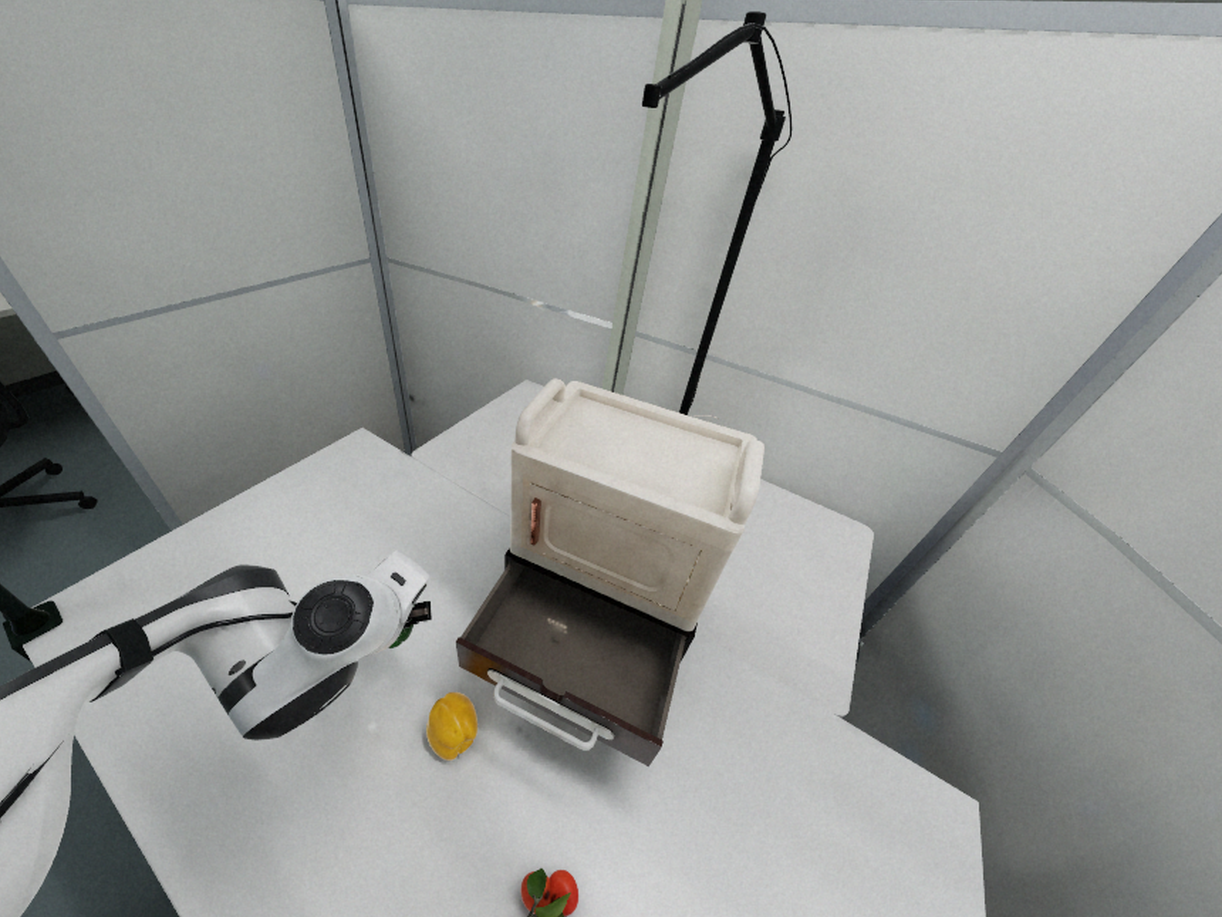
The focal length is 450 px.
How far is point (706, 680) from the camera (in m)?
0.87
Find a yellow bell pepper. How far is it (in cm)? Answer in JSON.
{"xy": [453, 728], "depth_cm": 71.5}
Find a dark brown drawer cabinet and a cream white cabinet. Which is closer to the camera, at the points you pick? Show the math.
Dark brown drawer cabinet: at (523, 644), depth ≈ 77.5 cm
Cream white cabinet: at (584, 521), depth ≈ 68.6 cm
Depths: 68.6 < 77.5
Closer: cream white cabinet
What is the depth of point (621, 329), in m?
1.39
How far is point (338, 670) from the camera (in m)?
0.46
